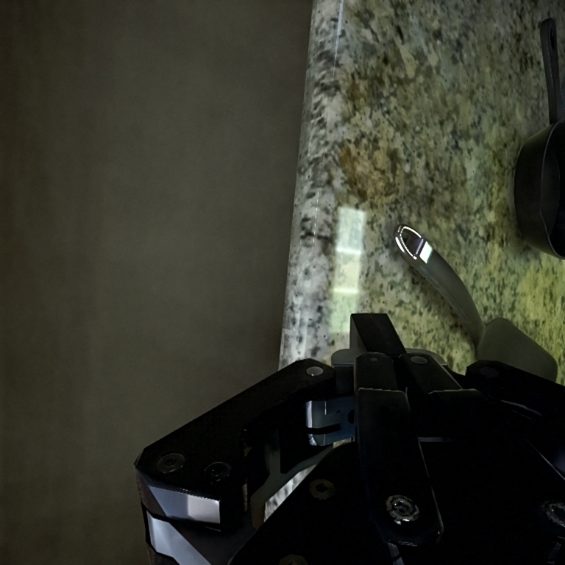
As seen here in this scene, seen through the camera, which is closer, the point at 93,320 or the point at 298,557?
the point at 298,557

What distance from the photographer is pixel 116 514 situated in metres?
0.370

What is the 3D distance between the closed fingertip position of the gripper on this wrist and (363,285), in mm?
141

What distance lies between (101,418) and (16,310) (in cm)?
11.6

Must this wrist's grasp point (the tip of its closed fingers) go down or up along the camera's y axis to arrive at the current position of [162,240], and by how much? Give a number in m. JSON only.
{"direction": "up", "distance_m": 0.061}

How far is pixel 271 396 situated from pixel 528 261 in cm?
48.5

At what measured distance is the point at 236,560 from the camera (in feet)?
0.215

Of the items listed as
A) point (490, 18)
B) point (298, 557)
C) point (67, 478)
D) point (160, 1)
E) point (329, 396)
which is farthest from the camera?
point (490, 18)

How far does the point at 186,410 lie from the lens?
40.7 cm

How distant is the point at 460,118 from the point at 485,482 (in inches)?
14.75

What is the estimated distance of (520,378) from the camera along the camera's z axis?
0.362 ft

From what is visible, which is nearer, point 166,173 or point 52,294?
point 52,294

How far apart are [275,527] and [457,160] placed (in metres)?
0.379

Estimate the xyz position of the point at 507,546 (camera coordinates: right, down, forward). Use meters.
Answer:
(0.037, 0.043, 0.067)

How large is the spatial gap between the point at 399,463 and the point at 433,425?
0.027 meters

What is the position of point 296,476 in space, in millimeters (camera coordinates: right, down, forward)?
(10, 132, 279)

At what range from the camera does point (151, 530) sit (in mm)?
82

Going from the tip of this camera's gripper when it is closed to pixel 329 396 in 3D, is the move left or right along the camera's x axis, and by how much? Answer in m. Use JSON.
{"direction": "left", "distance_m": 0.022}

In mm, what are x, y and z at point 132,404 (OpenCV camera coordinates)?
(-137, 112, 373)

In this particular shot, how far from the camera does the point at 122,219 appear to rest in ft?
1.174

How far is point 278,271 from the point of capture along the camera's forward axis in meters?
0.467

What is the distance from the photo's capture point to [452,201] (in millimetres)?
374

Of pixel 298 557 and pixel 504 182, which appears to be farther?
pixel 504 182

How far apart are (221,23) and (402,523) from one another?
1.499ft

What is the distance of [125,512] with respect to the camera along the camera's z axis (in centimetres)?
37.5

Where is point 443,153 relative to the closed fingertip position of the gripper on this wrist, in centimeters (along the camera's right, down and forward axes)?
(10.8, -13.6, 19.4)

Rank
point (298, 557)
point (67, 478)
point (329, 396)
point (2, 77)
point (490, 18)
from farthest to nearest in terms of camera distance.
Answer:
point (490, 18), point (67, 478), point (2, 77), point (329, 396), point (298, 557)
